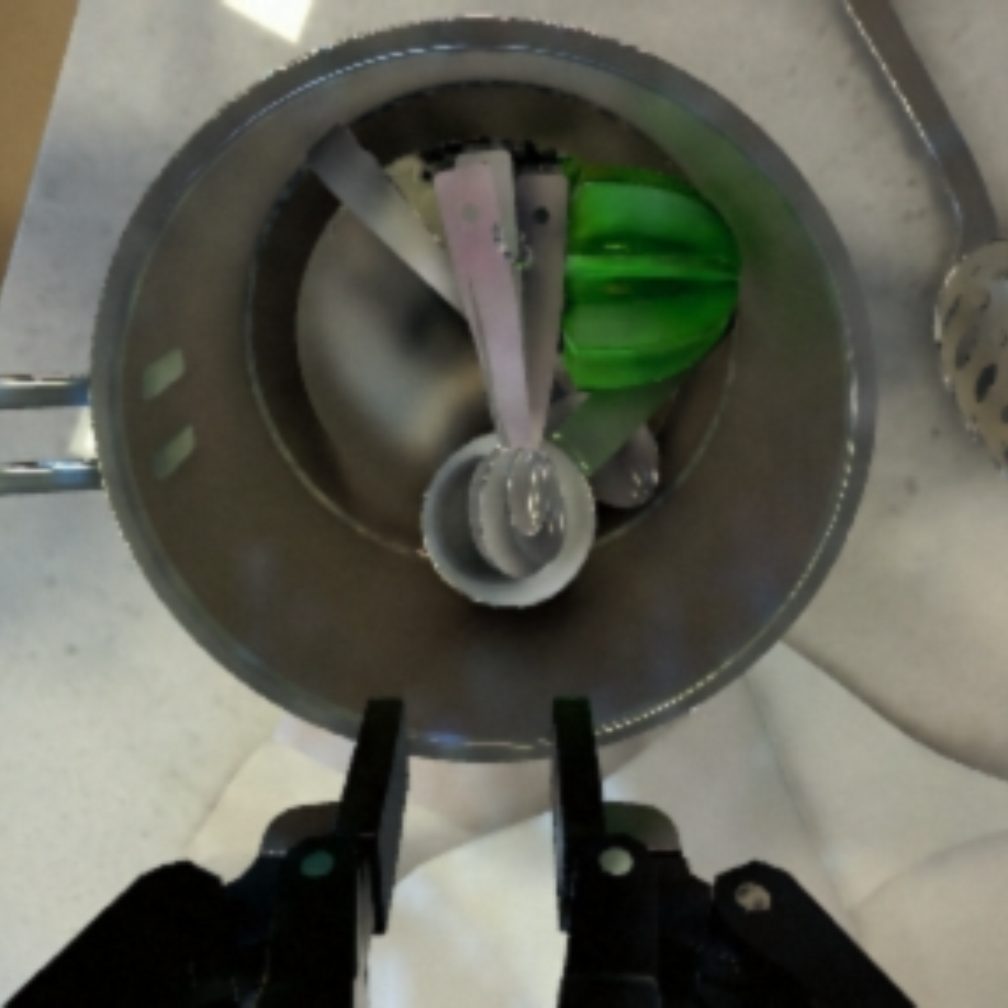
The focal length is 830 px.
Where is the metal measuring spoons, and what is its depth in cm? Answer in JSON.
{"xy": [491, 225], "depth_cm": 22.7}
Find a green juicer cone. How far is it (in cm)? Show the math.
Location: (659, 225)
Edges: (652, 172), (652, 381)
Apparent size = 381 − 172 = 209 px
Actual size ≈ 5.7 cm
Depth = focal length × actual size / apparent size = 830 × 5.7 / 209 = 22.6 cm
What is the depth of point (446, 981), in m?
0.33
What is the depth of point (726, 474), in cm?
26.2
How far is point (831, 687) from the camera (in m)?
0.34
